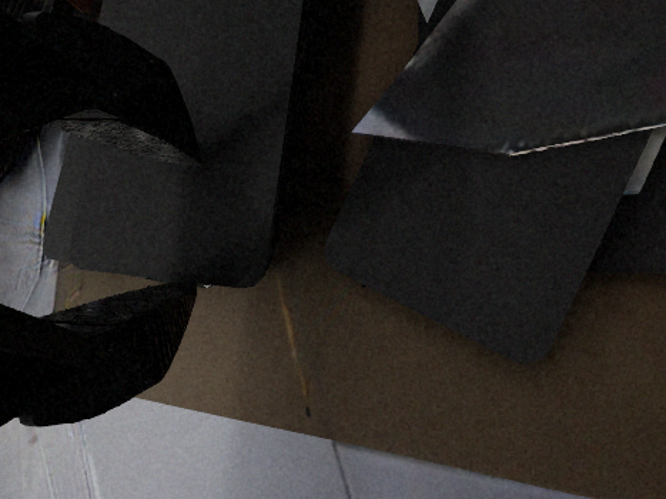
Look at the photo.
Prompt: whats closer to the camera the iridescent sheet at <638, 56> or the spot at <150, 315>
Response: The spot at <150, 315>

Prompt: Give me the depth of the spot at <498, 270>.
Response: 19.1 centimeters

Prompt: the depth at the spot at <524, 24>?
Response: 19.9 centimeters

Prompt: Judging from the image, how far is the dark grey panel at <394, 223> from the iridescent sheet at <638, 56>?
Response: 12.4 centimeters

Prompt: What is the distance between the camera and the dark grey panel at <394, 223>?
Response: 21.4 centimeters

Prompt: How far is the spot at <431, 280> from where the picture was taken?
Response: 20.3 centimeters

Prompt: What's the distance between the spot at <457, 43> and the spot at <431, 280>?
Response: 11.6 centimeters

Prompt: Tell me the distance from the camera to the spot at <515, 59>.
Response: 19.9 centimeters

